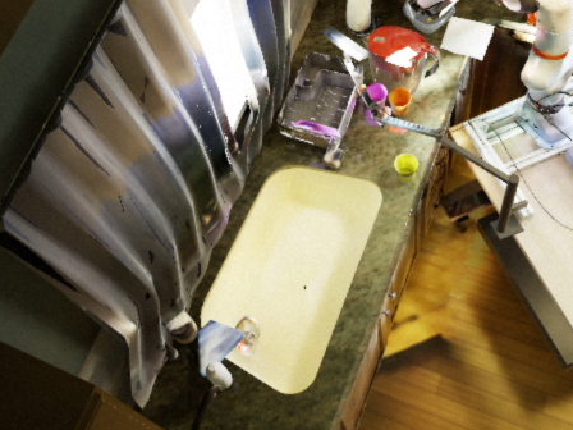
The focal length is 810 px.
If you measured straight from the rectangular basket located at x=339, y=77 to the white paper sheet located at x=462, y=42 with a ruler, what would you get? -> It's about 1.6 ft.
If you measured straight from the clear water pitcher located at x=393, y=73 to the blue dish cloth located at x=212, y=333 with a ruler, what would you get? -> It's about 3.6 ft.
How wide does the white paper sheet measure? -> The white paper sheet: about 0.5 ft.
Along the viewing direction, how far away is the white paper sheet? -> That's 10.0 ft.
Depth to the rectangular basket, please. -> Roughly 9.8 ft from the viewpoint.
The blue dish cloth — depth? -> Looks like 8.9 ft.
